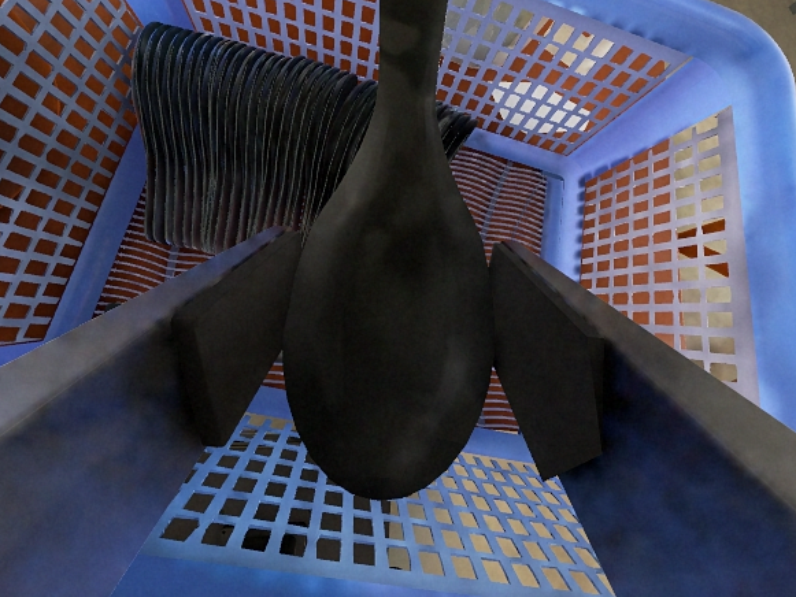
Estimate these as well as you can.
Please find the distance between the blue basket located at x=726, y=69 and the gripper's fingertips. (in mm) Answer: 282
